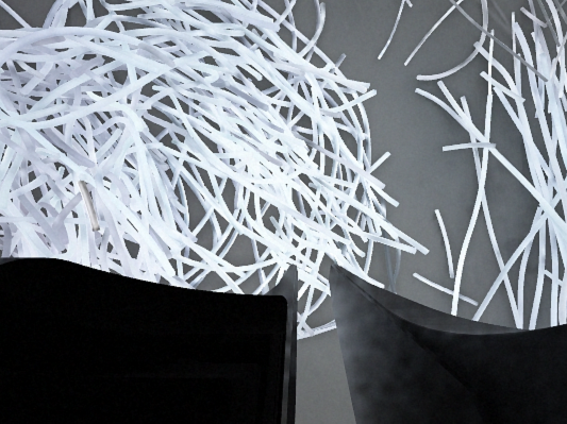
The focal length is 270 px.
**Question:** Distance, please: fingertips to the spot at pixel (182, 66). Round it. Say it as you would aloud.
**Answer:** Nineteen centimetres.

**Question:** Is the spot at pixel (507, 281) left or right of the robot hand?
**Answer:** Right.

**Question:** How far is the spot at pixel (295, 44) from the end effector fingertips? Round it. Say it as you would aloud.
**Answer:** Twenty-four centimetres.

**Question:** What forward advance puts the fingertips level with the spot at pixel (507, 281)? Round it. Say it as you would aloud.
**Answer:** Eight centimetres.

